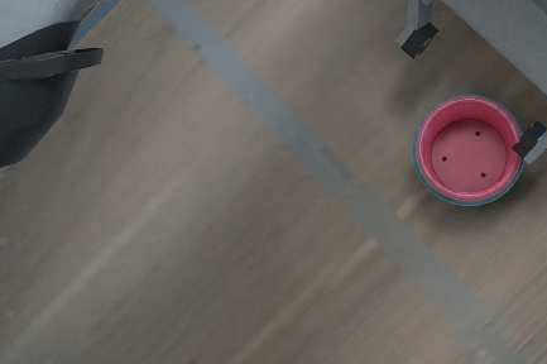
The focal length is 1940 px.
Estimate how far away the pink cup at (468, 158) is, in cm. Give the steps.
Physical span ≈ 6.2 cm
Edges: (468, 96), (468, 200)
Span in pixels = 200 - 96 = 104 px
Depth = focal length × physical span / span in pixels = 1940 × 6.2 / 104 = 115.7 cm
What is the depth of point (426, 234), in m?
1.185
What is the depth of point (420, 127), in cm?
115.2
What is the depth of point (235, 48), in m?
1.207
